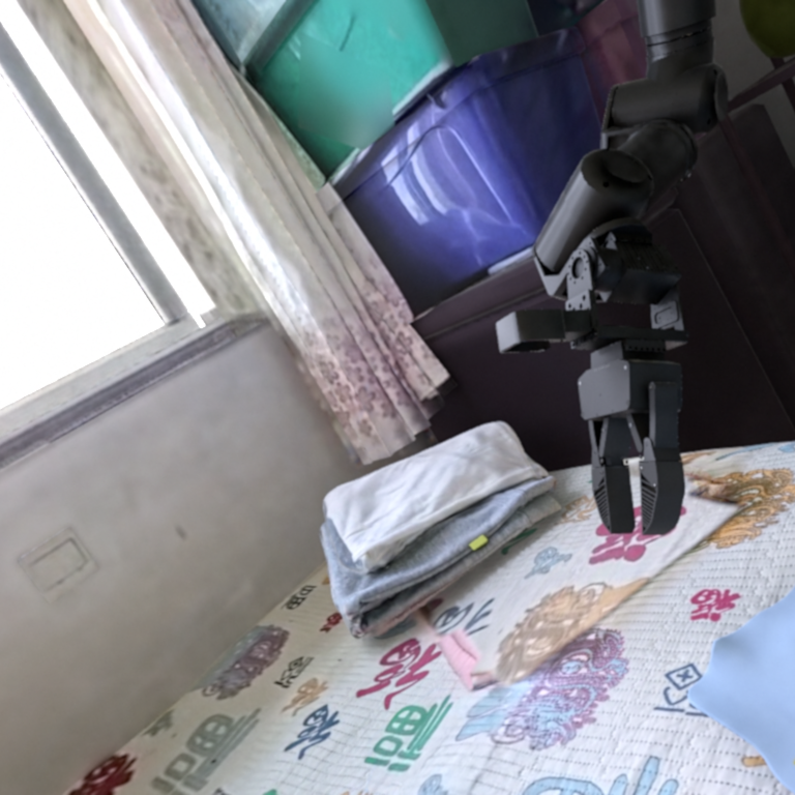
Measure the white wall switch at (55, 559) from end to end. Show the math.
Actual span ~ 8.8 cm
Edge pixels: (42, 542), (75, 587)
Span in the image = sqrt((75 - 42)**2 + (587 - 542)**2) = 56 px
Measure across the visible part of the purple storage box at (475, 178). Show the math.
Actual span ~ 53.9 cm
Edge pixels: (362, 274), (588, 84)
Span in the image = sqrt((588 - 362)**2 + (274 - 84)**2) = 295 px
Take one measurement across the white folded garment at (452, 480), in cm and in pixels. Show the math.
Actual span ~ 34.1 cm
Edge pixels: (332, 541), (521, 446)
Span in the image = sqrt((521 - 332)**2 + (541 - 446)**2) = 212 px
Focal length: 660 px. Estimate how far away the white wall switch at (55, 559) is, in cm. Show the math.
Distance from the camera = focal length * actual span / span in the image = 660 * 8.8 / 56 = 103.7 cm
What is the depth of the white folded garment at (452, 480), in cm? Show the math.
Distance from the camera = focal length * actual span / span in the image = 660 * 34.1 / 212 = 106.2 cm
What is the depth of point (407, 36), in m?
1.018
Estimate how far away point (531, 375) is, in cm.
115.5
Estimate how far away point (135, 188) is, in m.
1.393
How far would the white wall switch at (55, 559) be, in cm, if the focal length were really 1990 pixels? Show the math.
Distance from the camera = focal length * actual span / span in the image = 1990 * 8.8 / 56 = 312.7 cm
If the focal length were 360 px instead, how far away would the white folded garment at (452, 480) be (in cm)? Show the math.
Distance from the camera = focal length * actual span / span in the image = 360 * 34.1 / 212 = 57.9 cm
